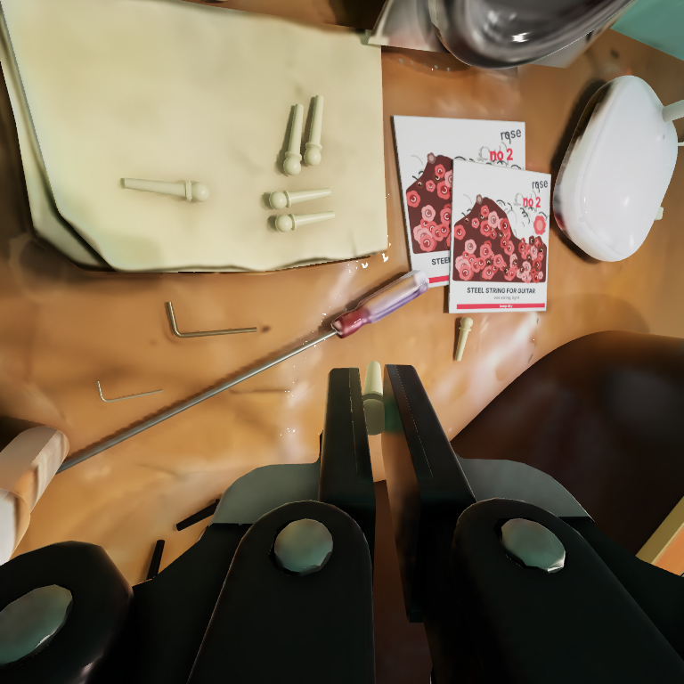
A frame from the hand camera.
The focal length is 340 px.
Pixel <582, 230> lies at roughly 9.1 inches from the camera.
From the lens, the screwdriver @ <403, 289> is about 7.3 inches away.
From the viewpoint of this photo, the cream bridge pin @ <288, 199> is 5.8 inches away.
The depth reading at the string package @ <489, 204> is 8.3 inches.
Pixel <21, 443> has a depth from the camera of 4.9 inches.
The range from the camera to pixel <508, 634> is 0.9 inches.
